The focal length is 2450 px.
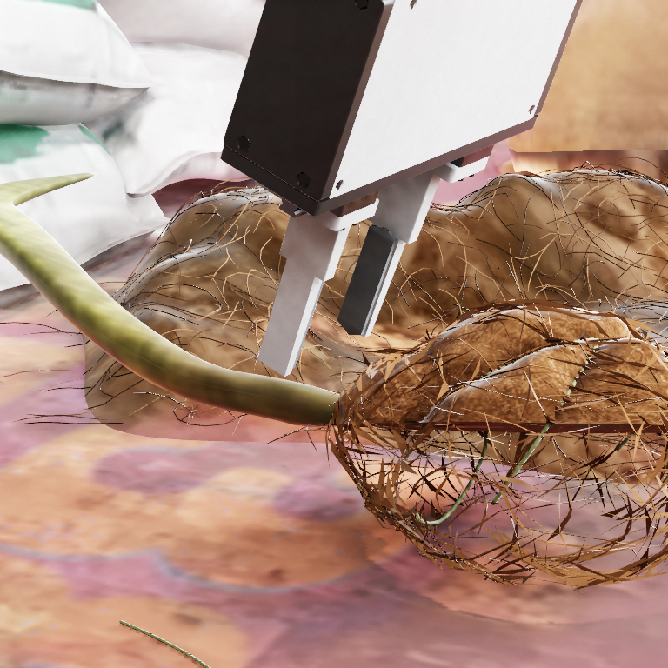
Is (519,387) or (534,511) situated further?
(534,511)

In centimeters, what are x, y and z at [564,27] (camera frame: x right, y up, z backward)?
(8.8, 11.6, -93.0)

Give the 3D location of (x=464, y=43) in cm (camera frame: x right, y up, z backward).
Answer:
(4.6, 10.2, -86.4)

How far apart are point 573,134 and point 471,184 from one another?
7.5 cm

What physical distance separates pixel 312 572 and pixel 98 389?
213mm

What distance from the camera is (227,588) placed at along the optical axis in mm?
888

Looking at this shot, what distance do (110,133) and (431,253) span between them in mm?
203

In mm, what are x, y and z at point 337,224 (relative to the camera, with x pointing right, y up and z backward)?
(1, 38, -864)

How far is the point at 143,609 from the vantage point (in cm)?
87.1

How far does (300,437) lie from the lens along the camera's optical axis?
103.2cm

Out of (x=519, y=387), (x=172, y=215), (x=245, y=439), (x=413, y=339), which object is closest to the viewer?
(x=519, y=387)

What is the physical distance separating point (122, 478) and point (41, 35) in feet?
0.974

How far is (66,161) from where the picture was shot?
1.244m

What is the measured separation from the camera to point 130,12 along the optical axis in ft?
4.347

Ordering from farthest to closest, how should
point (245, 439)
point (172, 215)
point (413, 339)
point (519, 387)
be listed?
point (172, 215)
point (413, 339)
point (245, 439)
point (519, 387)

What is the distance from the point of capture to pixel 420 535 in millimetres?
934

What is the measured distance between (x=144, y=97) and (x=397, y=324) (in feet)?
0.717

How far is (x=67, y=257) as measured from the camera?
1059mm

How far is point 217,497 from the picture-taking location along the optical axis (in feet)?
3.184

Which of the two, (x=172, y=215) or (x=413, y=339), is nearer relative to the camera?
(x=413, y=339)

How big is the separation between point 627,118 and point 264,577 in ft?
1.727

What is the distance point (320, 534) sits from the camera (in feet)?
3.067

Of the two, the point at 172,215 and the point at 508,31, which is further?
the point at 172,215
